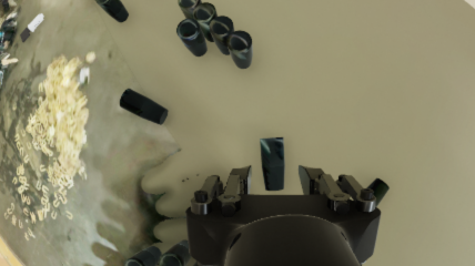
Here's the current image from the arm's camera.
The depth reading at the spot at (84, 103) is 28.4 cm.
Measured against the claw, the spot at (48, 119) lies left.
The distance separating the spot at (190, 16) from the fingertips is 17.8 cm.
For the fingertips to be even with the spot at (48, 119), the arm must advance 4.6 cm.
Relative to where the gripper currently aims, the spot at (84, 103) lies 23.4 cm to the left and 5.5 cm up.
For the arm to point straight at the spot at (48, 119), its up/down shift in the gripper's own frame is 3.4 cm up.
